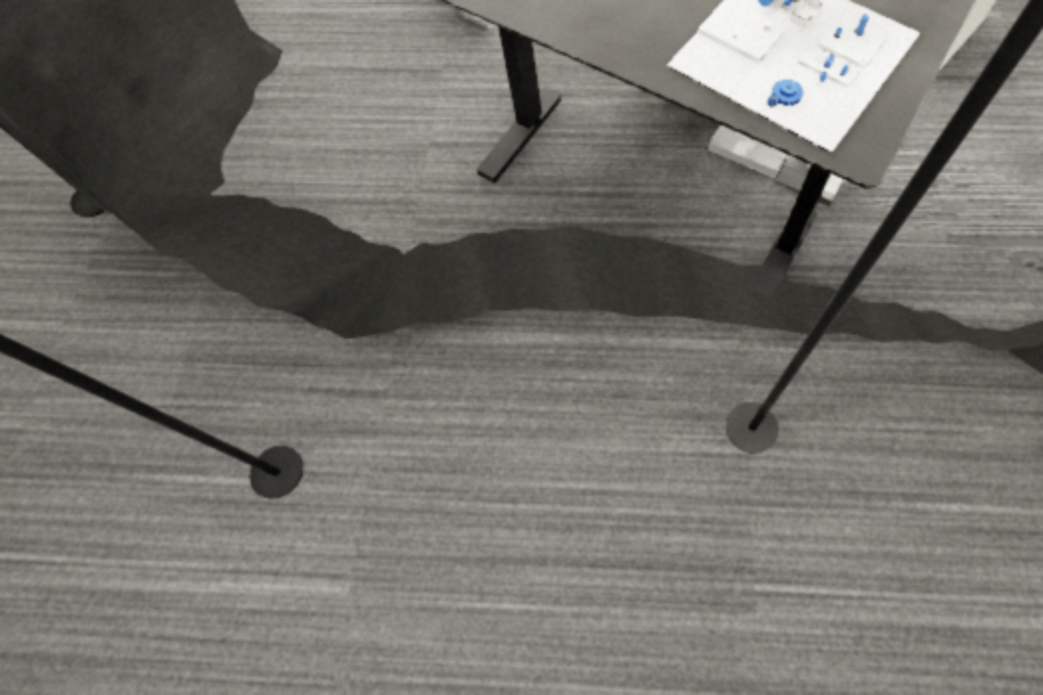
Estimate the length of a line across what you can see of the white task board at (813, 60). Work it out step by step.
Actual size ≈ 37.9 cm
Edge pixels: (716, 9), (875, 93)
Size in the image = √((875 − 716)² + (93 − 9)²) = 180 px
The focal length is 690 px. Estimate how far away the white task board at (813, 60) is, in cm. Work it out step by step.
Distance from the camera = focal length × actual size ÷ size in the image = 690 × 37.9 ÷ 180 = 145.3 cm
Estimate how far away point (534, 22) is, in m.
1.50
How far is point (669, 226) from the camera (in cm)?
213.8
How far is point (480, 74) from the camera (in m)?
2.43
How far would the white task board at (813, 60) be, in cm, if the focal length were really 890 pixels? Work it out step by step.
Distance from the camera = focal length × actual size ÷ size in the image = 890 × 37.9 ÷ 180 = 187.4 cm
